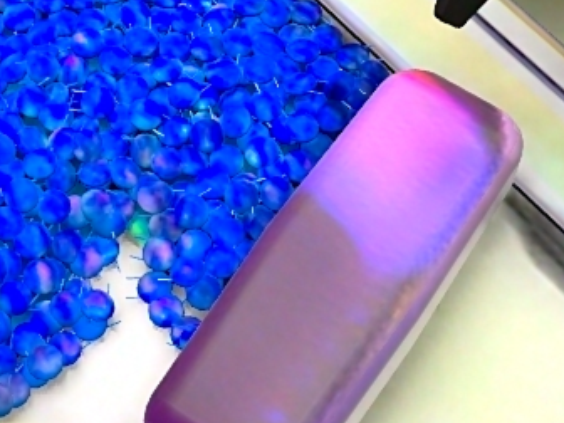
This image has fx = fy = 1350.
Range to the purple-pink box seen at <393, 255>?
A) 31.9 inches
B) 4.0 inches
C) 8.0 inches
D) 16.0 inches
D
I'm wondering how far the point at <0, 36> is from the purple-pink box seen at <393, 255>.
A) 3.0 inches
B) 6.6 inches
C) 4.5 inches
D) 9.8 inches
B
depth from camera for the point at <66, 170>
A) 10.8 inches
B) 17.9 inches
B
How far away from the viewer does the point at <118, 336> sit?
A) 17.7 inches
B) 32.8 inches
A
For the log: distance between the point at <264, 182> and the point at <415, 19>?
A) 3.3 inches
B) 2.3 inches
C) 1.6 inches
A
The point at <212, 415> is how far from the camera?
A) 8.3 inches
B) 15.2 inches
B
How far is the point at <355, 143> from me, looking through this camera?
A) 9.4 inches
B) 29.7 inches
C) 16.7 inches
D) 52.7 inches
C
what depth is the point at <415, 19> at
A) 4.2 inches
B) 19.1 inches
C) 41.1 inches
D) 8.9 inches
B
